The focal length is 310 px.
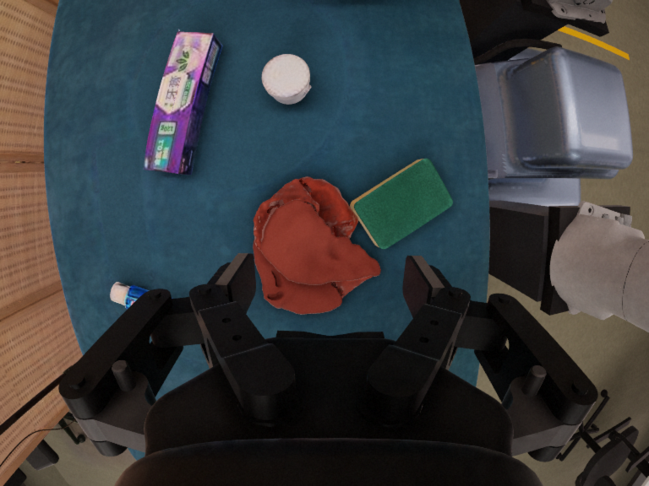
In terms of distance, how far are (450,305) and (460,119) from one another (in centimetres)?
35.8

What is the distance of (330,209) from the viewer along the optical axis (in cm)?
37.2

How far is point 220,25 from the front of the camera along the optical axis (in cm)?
34.1

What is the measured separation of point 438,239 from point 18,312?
4.206 feet

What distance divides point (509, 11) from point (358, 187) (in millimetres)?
433

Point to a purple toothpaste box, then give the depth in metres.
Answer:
(203, 59), 0.314 metres

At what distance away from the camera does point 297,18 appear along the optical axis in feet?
1.121

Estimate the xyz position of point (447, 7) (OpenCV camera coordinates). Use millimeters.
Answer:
(178, -342, 336)

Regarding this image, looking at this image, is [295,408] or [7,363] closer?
[295,408]

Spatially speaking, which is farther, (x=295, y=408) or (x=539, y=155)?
(x=539, y=155)

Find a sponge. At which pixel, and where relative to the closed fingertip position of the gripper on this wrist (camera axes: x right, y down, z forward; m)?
(415, 181), offset (0.105, -0.087, 0.203)

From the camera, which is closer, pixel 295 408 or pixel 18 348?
pixel 295 408

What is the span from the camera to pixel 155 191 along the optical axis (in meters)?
0.383

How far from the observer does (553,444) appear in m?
0.054

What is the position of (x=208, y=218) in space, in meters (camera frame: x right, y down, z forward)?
(-0.153, -0.032, 0.391)

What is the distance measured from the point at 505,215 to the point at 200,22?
0.599 meters

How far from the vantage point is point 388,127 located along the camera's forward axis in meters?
0.371

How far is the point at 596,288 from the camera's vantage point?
299 mm

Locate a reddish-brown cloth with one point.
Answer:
(303,233)

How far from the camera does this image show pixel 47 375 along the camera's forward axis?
2.610ft
